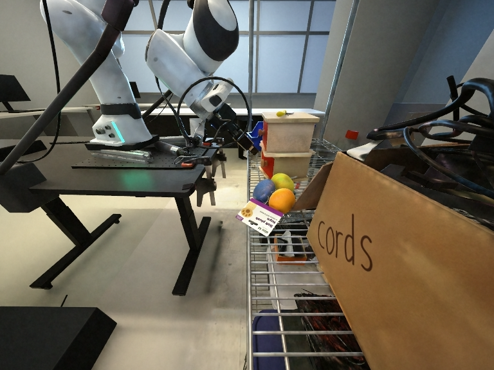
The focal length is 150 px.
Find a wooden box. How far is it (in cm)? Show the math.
Position in the image: (283, 143)
Endpoints: (258, 134), (313, 134)
Span in pixels = 313 - 258 = 55 px
Physical span: about 16.6 cm
Distance = focal length * physical span / span in pixels = 150 * 16.6 / 55 = 45.3 cm
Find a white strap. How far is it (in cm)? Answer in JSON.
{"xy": [356, 153], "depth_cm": 20.5}
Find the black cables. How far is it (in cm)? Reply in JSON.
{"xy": [486, 83], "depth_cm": 11.9}
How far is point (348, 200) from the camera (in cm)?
21.0
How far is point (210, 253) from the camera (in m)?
1.085
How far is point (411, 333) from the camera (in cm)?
13.6
